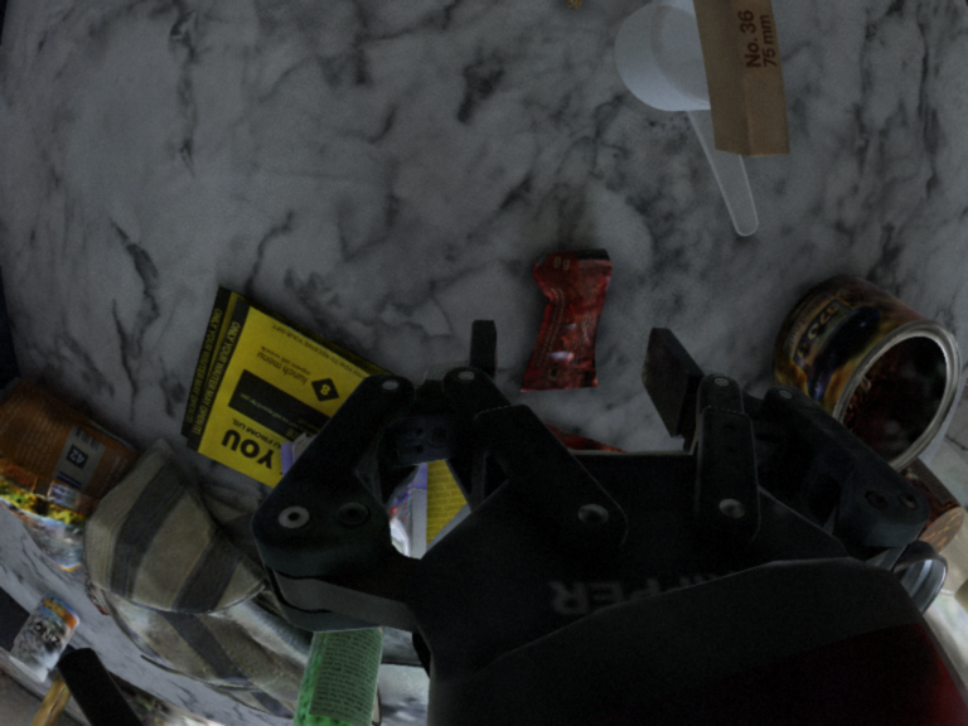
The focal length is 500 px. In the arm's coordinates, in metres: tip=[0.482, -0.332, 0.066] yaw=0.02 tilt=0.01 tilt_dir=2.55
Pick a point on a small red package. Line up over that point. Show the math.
Small red package: at (562, 364)
Where the gripper would land: (555, 306)
Offset right in the image ≈ 0.007 m
Offset up in the image ≈ -0.029 m
Image right, in the arm's axes = (cos(yaw), sin(yaw)) = (cos(0.02), sin(0.02)) = (1.000, 0.020)
Image up, in the arm's axes = (-sin(yaw), cos(yaw)) = (-0.020, 1.000)
Move = offset right · image right + offset up · image up = 0.007 · (1.000, 0.020) + (-0.029) · (-0.020, 1.000) = (0.008, -0.029) m
Target = tip + move = (0.482, -0.332) + (0.008, -0.029) = (0.490, -0.361) m
Distance to move = √(0.008² + (-0.029)²) = 0.030 m
Lined up before the move (within 0.02 m)? 0.030 ≥ 0.02, so no
